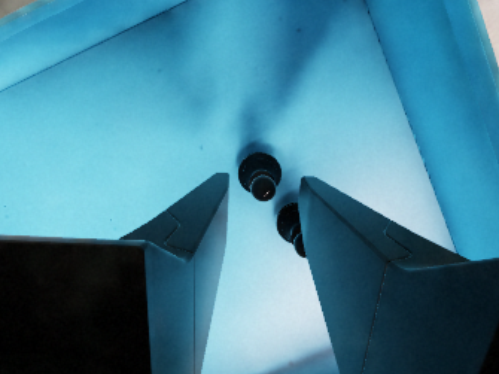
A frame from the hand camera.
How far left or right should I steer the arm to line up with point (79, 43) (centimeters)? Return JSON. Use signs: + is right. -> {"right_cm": -6.0}
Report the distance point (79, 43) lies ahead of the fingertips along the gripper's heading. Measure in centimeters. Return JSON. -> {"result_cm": 2.2}
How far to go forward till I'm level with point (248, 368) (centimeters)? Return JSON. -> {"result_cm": 1.0}
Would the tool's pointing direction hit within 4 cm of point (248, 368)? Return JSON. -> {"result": false}
